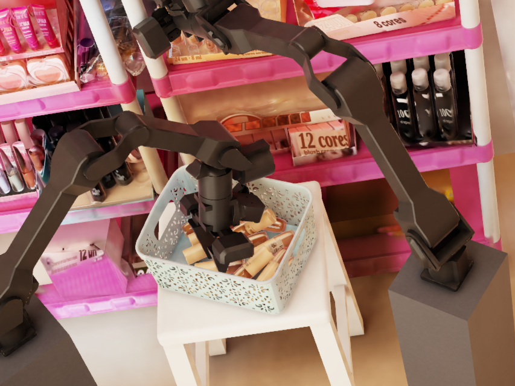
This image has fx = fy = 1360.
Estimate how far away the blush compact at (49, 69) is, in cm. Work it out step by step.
Physical span ≈ 6.4 cm
Opposite edges: (29, 73), (66, 67)
Apparent span = √((66 − 29)² + (73 − 67)²) = 37 px
Depth = focal length × physical span / apparent span = 1360 × 6.4 / 37 = 235.2 cm
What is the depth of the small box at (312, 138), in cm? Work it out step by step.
Physical span ≈ 10.5 cm
Opposite edges: (291, 142), (347, 132)
Apparent span = √((347 − 291)² + (142 − 132)²) = 57 px
Depth = focal length × physical span / apparent span = 1360 × 10.5 / 57 = 250.5 cm
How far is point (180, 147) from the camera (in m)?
2.144
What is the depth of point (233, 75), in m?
2.366
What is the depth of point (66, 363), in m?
2.225
